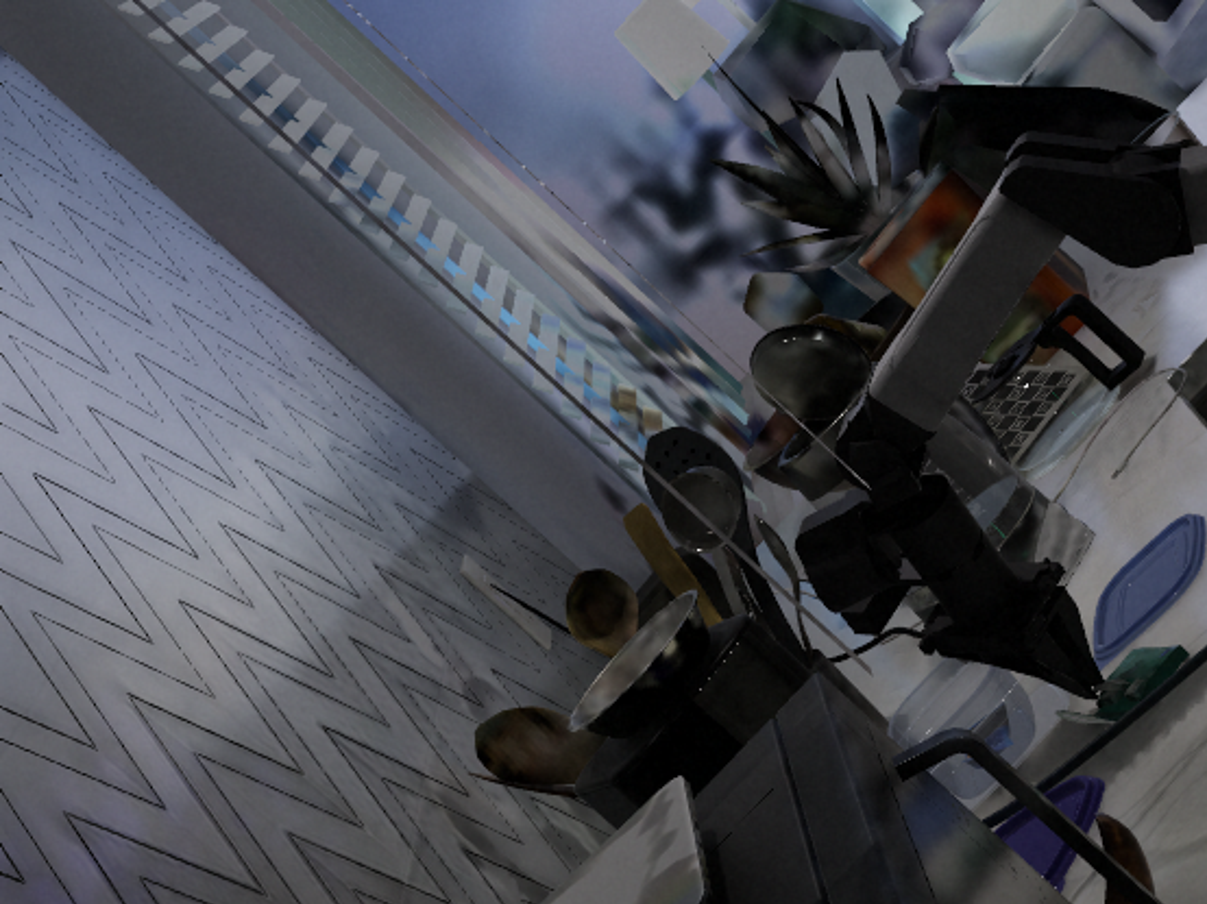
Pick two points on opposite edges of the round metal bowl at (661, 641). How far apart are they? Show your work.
Real size ~ 11.6 cm
Opposite edges: (595, 732), (701, 613)
Size in the image = sqrt((701 - 595)**2 + (732 - 613)**2) = 159 px
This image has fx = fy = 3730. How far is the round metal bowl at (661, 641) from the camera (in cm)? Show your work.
Depth = focal length * real size / size in the image = 3730 * 11.6 / 159 = 272.1 cm
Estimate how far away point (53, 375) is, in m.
3.122
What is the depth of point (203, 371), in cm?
357.6
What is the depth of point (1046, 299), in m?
3.807
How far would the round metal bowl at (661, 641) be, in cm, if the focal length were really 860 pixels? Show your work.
Depth = focal length * real size / size in the image = 860 * 11.6 / 159 = 62.7 cm
